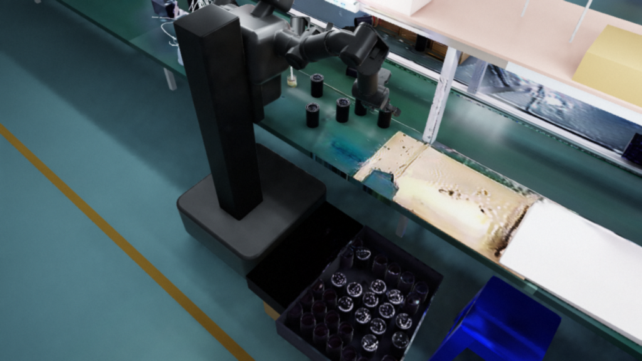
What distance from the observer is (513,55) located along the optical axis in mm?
1466

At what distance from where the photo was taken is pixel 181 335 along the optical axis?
2112 millimetres

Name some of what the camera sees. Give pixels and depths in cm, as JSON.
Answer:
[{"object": "cardboard sheet", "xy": [481, 209], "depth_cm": 169.5}, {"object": "white rail", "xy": [491, 104], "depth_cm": 211.2}, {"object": "black cylinder", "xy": [315, 109], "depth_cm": 193.0}, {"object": "white slab", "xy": [576, 269], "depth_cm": 149.8}]

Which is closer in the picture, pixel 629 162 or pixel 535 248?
pixel 535 248

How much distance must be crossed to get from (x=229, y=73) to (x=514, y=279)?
125.0 cm

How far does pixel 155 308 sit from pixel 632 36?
227.3 centimetres

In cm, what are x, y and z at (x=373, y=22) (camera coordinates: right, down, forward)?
(30.5, -92.1, 254.1)

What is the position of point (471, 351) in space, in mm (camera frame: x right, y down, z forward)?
(719, 817, 2082)

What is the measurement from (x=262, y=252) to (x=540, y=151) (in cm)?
133.7

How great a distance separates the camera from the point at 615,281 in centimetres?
146.8

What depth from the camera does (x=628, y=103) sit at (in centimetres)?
130.6

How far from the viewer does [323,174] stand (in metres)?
2.814

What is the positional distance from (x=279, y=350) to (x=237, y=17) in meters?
1.485

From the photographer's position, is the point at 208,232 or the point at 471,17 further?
the point at 208,232

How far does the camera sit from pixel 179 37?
1.494 m

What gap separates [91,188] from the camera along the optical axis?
2.709 metres

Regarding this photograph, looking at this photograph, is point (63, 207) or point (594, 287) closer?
point (594, 287)

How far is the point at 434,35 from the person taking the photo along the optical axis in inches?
62.81
